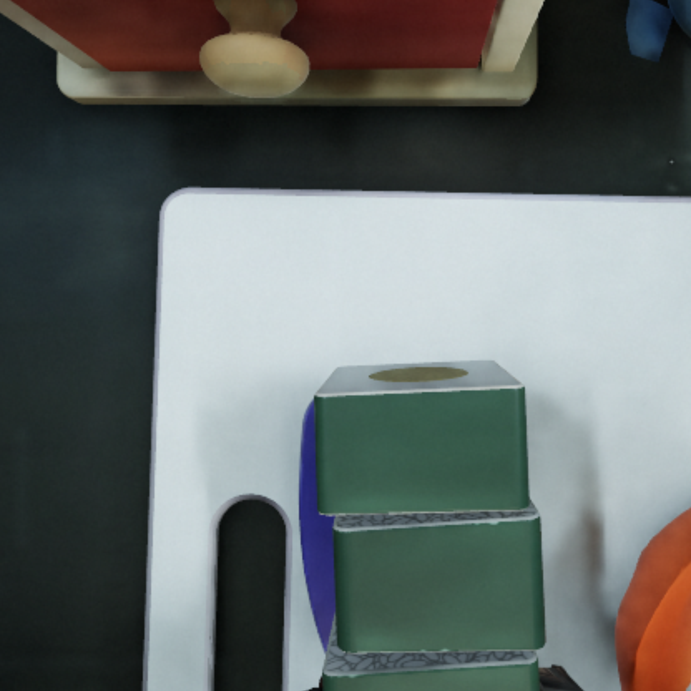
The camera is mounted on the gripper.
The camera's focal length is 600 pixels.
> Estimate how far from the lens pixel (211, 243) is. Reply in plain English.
The photo places pixel (211, 243) at a depth of 193 millimetres.
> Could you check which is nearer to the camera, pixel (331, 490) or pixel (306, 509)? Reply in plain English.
When pixel (331, 490) and pixel (306, 509) are compared by distance to the camera, the closer is pixel (331, 490).
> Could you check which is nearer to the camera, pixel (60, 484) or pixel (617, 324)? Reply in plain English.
Comparing pixel (60, 484) and pixel (617, 324), the smaller distance from the camera belongs to pixel (617, 324).
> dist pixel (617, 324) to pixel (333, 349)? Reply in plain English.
Measured point to point, pixel (617, 324) and pixel (333, 349) are 89 millimetres apart.
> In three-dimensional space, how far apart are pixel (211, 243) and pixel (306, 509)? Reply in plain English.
Pixel (211, 243) and pixel (306, 509) sit about 86 millimetres from each other.
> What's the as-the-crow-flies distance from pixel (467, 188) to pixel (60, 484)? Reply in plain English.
The distance from pixel (467, 188) to pixel (60, 484) is 162 millimetres.
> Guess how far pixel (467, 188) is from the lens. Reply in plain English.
Relative to the camera, pixel (467, 188) sits at a depth of 187 millimetres.
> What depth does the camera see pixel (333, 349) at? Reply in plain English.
Seen from the camera, pixel (333, 349) lies at a depth of 192 millimetres.
